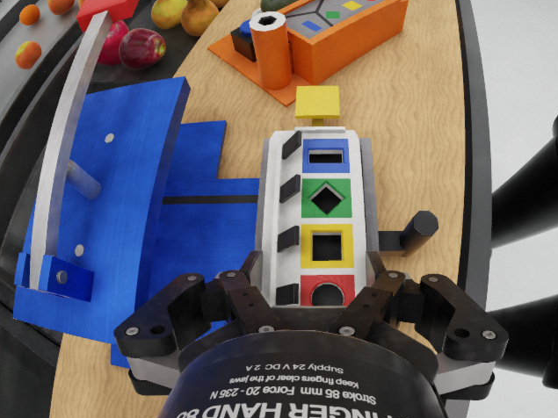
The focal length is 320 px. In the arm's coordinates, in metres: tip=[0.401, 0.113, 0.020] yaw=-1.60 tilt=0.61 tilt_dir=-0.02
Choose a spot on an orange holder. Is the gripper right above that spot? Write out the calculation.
Orange holder: pixel (274, 44)
Going straight down, the gripper lands at: (315, 270)
Offset right in the image ≈ -0.041 m
Offset up in the image ≈ 0.203 m
Image right, in the arm's axes = (cos(yaw), sin(yaw)) = (cos(-1.60), sin(-1.60)) = (-0.029, -1.000)
Image up, in the arm's axes = (-sin(yaw), cos(yaw)) = (1.000, -0.029)
Move = offset right × image right + offset up × image up = -0.041 × (-0.029, -1.000) + 0.203 × (1.000, -0.029) = (0.204, 0.035) m
Target = tip + move = (0.401, 0.113) + (0.204, 0.035) = (0.605, 0.148) m
Length of the move = √(0.204² + 0.035²) = 0.207 m
Lined up (within 0.02 m)? 0.207 ≥ 0.02, so no
